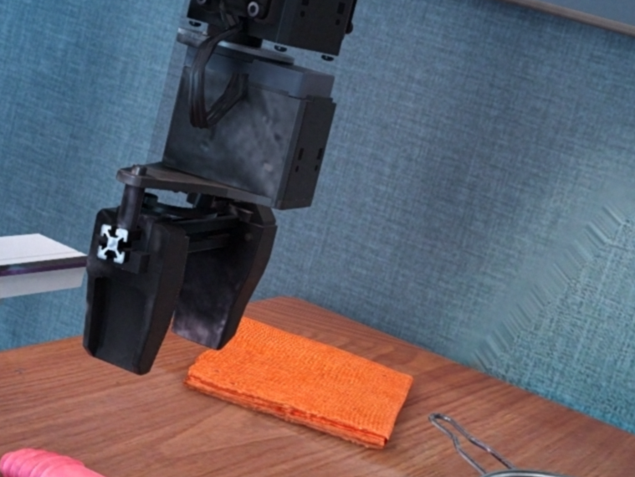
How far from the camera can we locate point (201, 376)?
65.6cm

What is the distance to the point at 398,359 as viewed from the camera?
0.800 m

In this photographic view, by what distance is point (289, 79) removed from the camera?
17.13 inches

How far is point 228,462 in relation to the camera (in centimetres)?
58.0

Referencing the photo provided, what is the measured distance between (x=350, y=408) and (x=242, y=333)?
0.297ft

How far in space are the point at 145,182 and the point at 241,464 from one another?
0.201m

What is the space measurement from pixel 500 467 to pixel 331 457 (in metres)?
0.096

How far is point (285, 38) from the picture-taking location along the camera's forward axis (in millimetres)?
424

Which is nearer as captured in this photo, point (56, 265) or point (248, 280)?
point (248, 280)

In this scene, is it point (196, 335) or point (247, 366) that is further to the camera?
point (247, 366)

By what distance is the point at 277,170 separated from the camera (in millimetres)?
439

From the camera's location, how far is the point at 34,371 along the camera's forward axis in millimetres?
624

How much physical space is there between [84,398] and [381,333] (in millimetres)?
279

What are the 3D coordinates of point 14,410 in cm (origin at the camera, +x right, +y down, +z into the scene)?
(-12.8, 7.3, 57.4)

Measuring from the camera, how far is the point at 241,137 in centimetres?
44.3

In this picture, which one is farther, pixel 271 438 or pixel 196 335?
pixel 271 438

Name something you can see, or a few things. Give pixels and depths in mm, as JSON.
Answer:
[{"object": "fork", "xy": [29, 462], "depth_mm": 493}, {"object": "orange towel", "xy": [301, 396], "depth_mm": 667}]

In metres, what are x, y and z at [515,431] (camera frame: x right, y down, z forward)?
(0.106, 0.103, 0.725)
